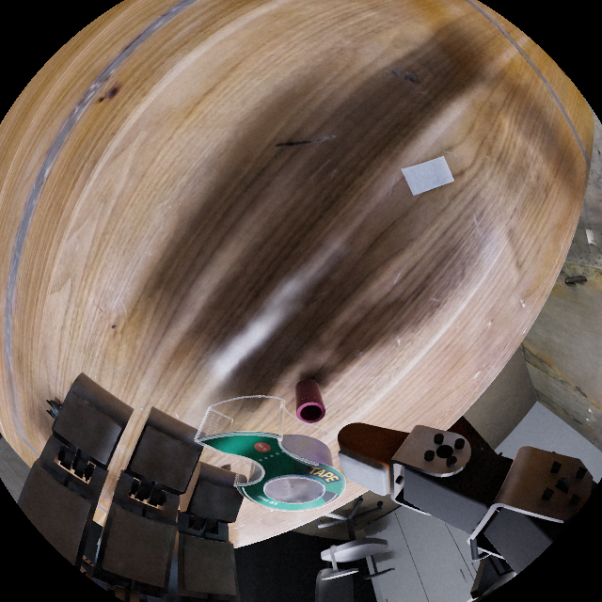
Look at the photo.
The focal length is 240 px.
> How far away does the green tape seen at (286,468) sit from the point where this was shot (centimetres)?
8.4 cm
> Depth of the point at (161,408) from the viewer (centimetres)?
16.5 cm
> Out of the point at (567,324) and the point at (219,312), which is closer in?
The point at (219,312)
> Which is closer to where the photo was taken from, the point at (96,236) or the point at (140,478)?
The point at (140,478)
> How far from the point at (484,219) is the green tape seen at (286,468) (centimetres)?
21.1 cm
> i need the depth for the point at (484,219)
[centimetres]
14.3 cm
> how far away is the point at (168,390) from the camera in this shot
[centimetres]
16.0 cm
